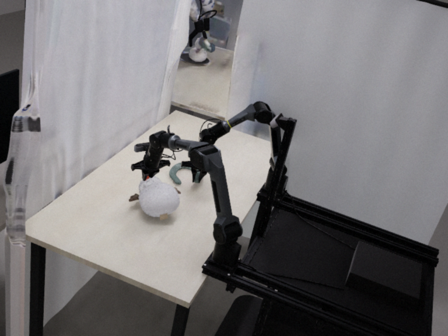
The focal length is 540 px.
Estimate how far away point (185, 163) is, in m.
2.348
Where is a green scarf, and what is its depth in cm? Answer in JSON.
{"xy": [172, 174], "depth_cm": 247.9}
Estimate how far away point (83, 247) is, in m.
1.957
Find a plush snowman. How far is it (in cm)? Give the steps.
Location: (156, 199)
Edge pixels: (138, 186), (176, 210)
Span in pixels = sqrt((176 - 138)**2 + (210 - 186)**2) = 45 px
Physical span ~ 18.8 cm
Depth = focal length * physical span / span in pixels = 540 * 18.8 / 45 = 225.6 cm
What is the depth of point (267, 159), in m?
2.839
